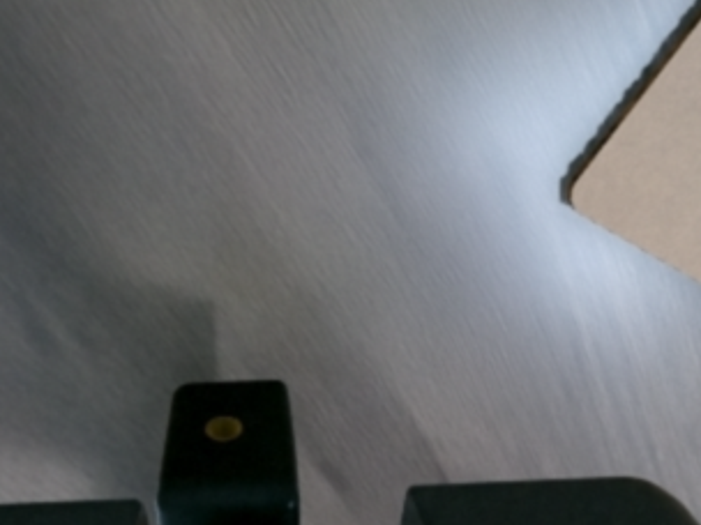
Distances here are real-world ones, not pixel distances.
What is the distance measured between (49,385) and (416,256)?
0.309 ft

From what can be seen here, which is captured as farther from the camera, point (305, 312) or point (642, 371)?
point (642, 371)

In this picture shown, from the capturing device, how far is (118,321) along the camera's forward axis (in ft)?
0.49

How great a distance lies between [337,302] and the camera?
0.16m

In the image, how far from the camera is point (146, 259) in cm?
14.4

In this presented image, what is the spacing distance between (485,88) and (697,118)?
4.5 cm

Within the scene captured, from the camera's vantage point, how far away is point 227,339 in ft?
0.51

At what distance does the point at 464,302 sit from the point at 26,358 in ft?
0.35

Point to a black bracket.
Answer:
(227,489)

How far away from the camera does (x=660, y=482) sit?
0.20 metres

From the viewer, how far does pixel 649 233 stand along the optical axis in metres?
0.16

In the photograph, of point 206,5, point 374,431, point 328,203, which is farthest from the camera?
point 374,431

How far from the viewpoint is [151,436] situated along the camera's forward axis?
16.6 cm

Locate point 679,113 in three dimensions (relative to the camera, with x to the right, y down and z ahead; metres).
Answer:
(0.067, -0.030, 0.146)

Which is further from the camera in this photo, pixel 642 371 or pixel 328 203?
pixel 642 371

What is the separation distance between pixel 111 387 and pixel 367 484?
0.08 metres

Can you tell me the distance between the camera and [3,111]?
0.13 metres

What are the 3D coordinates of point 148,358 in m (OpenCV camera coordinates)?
(-0.050, 0.023, 0.155)
